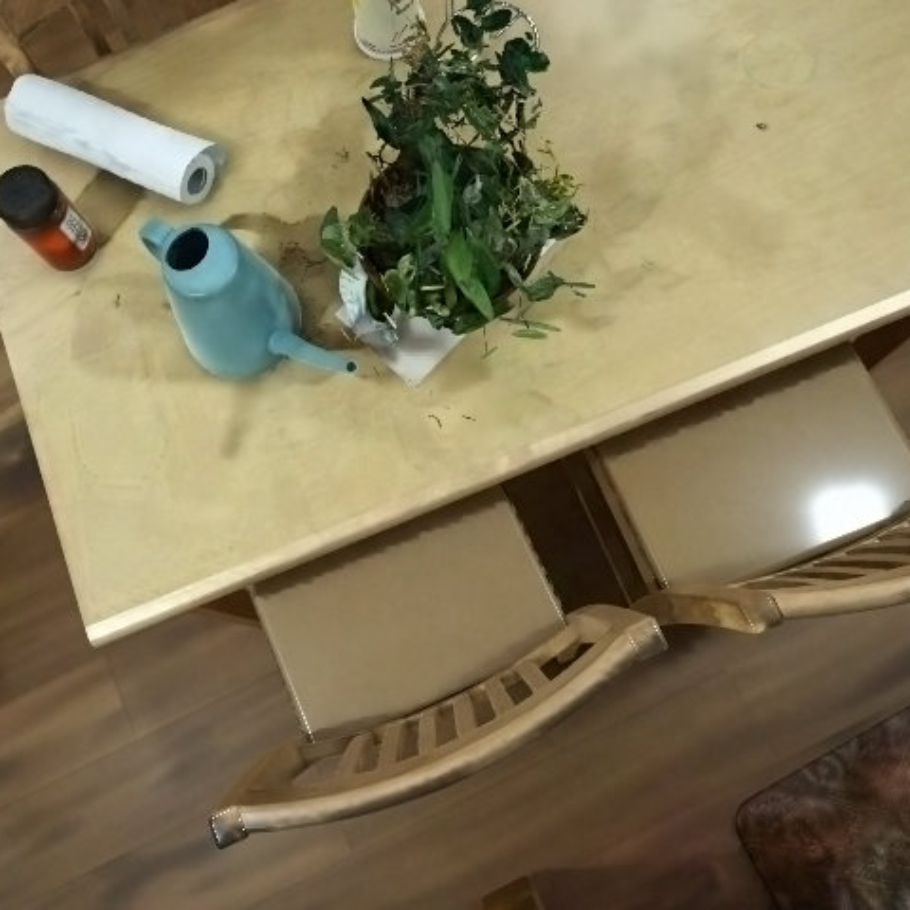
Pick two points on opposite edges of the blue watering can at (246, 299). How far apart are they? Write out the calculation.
Physical span ≈ 13.5 cm
Edge pixels: (189, 348), (278, 273)
Span in pixels = √((278 - 189)² + (348 - 273)²) = 116 px
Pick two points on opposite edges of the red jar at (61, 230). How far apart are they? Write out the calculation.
Physical span ≈ 7.2 cm
Edge pixels: (36, 253), (81, 213)
Span in pixels = √((81 - 36)² + (253 - 213)²) = 60 px
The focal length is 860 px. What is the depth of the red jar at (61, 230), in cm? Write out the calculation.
Depth = focal length · physical span / span in pixels = 860 · 7.2 / 60 = 103.2 cm
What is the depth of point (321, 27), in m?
1.148
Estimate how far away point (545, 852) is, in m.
1.540
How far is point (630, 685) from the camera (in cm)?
159.4
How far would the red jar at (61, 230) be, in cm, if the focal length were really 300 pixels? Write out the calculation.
Depth = focal length · physical span / span in pixels = 300 · 7.2 / 60 = 36.0 cm
